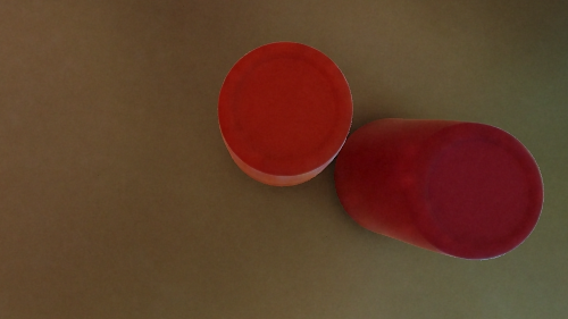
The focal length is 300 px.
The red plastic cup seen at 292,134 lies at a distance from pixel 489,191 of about 7.7 cm.
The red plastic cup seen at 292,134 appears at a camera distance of 11.3 cm.
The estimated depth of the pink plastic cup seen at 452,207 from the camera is 11.5 cm.
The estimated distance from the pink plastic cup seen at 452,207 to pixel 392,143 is 3.7 cm.
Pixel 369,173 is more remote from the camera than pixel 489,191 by 3.2 cm.
